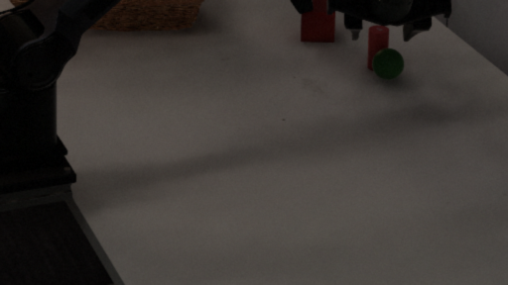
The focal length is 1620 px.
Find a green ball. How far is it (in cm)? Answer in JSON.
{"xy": [393, 59], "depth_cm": 223.5}
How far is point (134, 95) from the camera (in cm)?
221.3
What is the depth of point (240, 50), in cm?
234.5
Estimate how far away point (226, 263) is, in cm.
183.5
